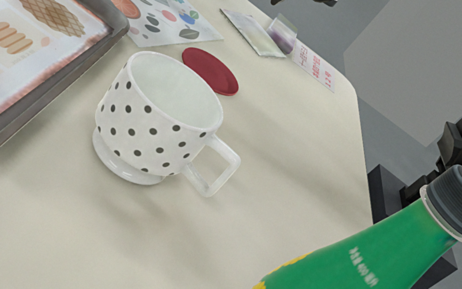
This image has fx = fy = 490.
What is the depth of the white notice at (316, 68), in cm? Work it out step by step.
Real span ≈ 10.1 cm
Edge pixels: (294, 50), (334, 82)
Apparent span = √((334 − 294)² + (82 − 50)²) = 51 px
Depth = focal length × real span ÷ apparent span = 490 × 10.1 ÷ 51 = 97.0 cm
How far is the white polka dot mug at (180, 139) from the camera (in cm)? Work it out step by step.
Real span ≈ 11.9 cm
Edge pixels: (107, 90), (232, 174)
Apparent span = √((232 − 107)² + (174 − 90)²) = 151 px
Depth = focal length × real span ÷ apparent span = 490 × 11.9 ÷ 151 = 38.6 cm
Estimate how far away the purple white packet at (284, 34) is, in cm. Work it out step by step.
Real span ≈ 5.9 cm
Edge pixels: (271, 22), (294, 43)
Apparent span = √((294 − 271)² + (43 − 22)²) = 31 px
Depth = focal length × real span ÷ apparent span = 490 × 5.9 ÷ 31 = 93.3 cm
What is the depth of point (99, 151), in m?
0.407
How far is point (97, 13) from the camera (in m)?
0.567
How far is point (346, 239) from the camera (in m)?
0.256
